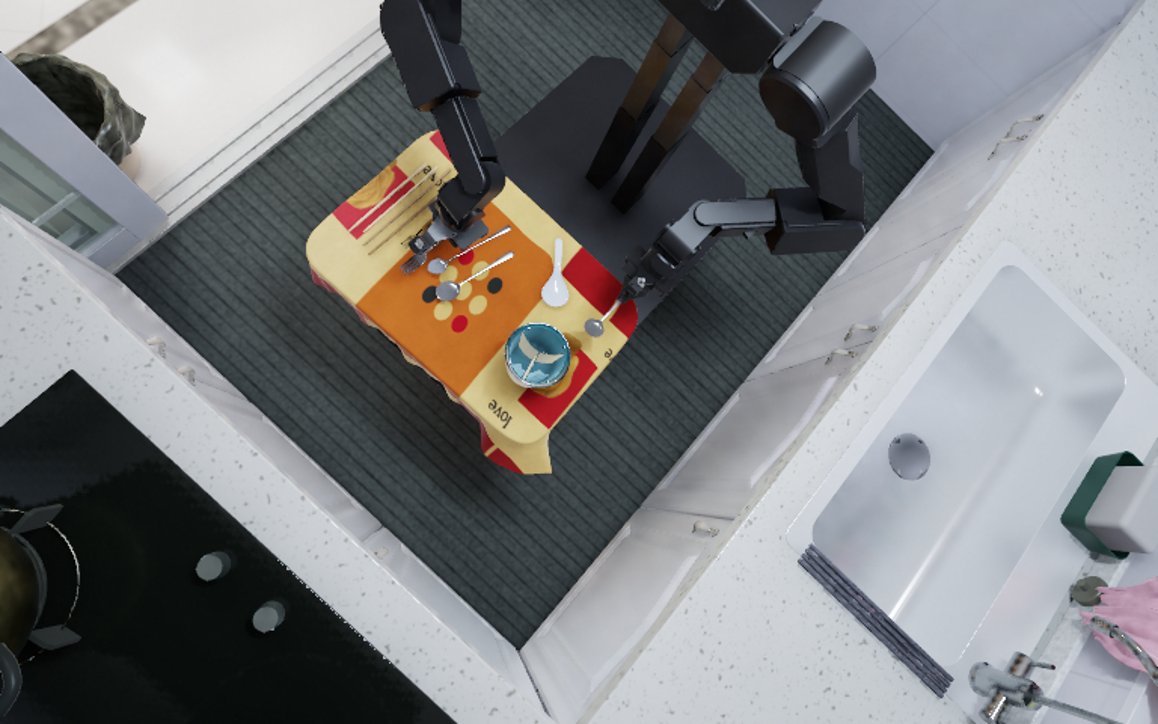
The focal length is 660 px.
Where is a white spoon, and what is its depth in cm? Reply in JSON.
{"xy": [555, 290], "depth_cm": 139.5}
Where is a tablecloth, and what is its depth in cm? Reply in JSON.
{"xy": [471, 325], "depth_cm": 134.8}
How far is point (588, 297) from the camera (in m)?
1.41
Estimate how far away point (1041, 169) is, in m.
1.38
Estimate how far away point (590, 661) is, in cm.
125.6
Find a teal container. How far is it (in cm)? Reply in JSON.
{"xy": [537, 340], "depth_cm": 133.4}
